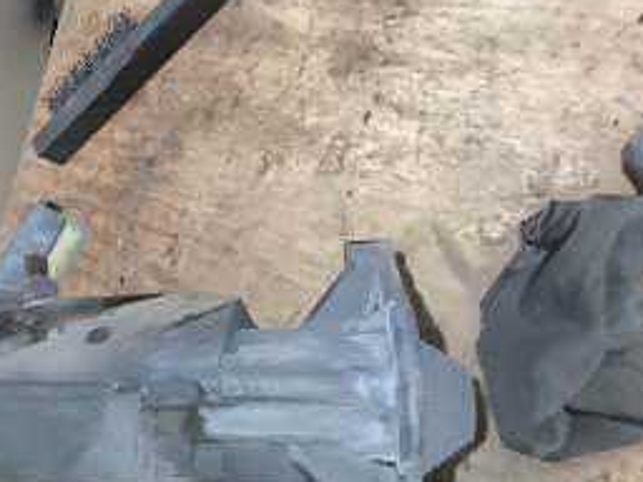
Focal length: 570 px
Pixel <109, 101> is more remote from the camera than the grey rag cloth located at <639, 380> by 23.1 cm.
From the viewpoint of this photo, the grey housing located at <84, 370> is 22.4 cm away.
The wire brush located at <119, 79> is at a depth of 46.6 cm.
In camera coordinates, pixel <106, 445> has a depth of 22.6 cm.
The photo places pixel <66, 121> at a depth of 47.9 cm.
Seen from the camera, pixel <212, 385> lies at a depth of 22.5 cm.
The camera's distance to pixel <639, 402> comes out to 24.6 cm.
The camera's distance to pixel <282, 340> comes out to 25.8 cm.
